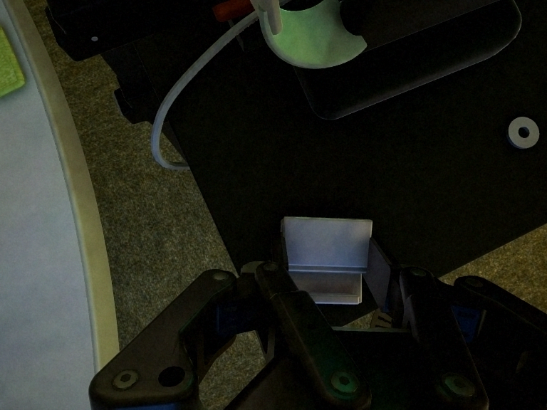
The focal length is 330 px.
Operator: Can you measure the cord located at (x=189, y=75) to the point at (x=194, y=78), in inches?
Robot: roughly 1.0 inches
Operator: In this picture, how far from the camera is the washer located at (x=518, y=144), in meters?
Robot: roughly 0.197 meters
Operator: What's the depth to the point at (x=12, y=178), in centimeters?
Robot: roughly 20.1 centimeters
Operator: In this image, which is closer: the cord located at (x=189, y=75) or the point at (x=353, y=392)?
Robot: the point at (x=353, y=392)
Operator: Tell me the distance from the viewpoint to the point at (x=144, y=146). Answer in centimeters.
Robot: roughly 93.2 centimeters
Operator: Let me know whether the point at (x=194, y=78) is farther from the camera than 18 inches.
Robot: no
